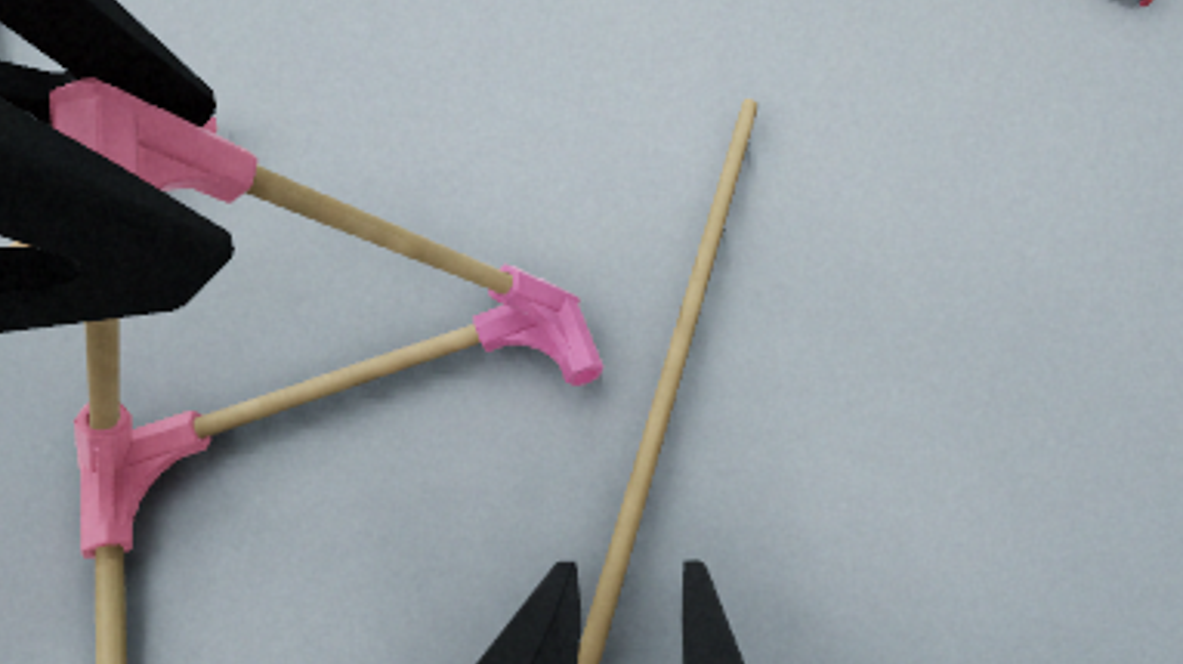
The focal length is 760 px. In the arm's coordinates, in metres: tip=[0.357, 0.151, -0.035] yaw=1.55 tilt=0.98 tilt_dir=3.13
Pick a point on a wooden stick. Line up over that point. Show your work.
Wooden stick: pixel (610, 585)
Spot straight below the gripper: (646, 616)
Error right in the picture ≈ -0.007 m
Error up in the picture ≈ 0.006 m
Picture right, in the arm's axes = (cos(yaw), sin(yaw)) = (cos(1.55), sin(1.55)) = (0.021, 1.000)
Picture up, in the arm's axes = (-sin(yaw), cos(yaw)) = (-1.000, 0.021)
Move = error right · picture right + error up · picture up = -0.007 · (0.021, 1.000) + 0.006 · (-1.000, 0.021) = (-0.006, -0.007) m
Goal = tip + move = (0.357, 0.151) + (-0.006, -0.007) = (0.351, 0.144) m
Distance to move = √((-0.006)² + (-0.007)²) = 0.009 m
Already lined up (within 0.02 m)? 0.009 < 0.02, so yes
